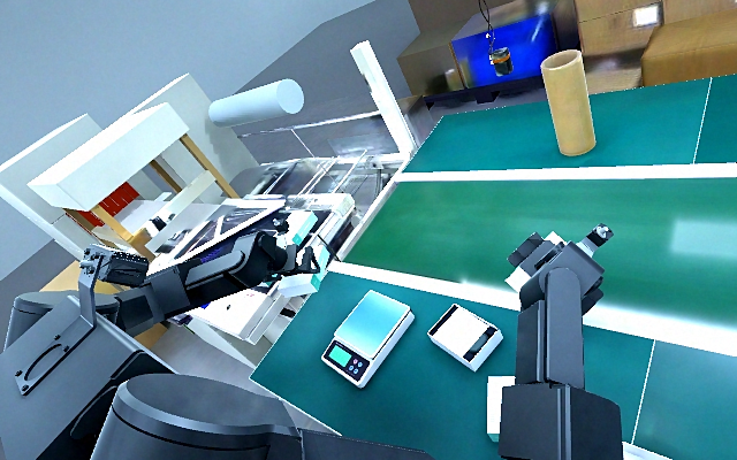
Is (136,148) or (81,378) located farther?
(136,148)

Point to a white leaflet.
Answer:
[460, 328]

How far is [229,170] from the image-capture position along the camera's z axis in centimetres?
226.2

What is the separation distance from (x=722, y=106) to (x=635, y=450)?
0.895m

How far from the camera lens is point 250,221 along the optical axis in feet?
4.848

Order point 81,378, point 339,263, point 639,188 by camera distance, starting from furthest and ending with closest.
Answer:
point 339,263 → point 639,188 → point 81,378

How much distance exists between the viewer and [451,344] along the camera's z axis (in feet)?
2.693

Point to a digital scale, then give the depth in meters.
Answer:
(367, 321), 0.959 meters

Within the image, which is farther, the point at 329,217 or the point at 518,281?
the point at 329,217

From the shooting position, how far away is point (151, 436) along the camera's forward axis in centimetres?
24.6

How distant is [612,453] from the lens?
1.327ft

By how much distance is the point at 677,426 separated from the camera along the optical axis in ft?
1.912

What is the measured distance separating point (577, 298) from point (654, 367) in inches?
11.34

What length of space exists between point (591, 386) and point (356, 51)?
1.186m

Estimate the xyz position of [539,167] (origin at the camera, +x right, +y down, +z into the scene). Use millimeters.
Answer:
(485, -178, 1141)

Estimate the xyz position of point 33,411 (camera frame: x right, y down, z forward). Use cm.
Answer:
(-28.2, 15.3, 33.9)

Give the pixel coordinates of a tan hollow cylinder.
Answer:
(562, 98)

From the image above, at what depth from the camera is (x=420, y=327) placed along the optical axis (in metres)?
0.925

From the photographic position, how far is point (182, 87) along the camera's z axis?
2.045 metres

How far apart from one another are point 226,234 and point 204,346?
1412 millimetres
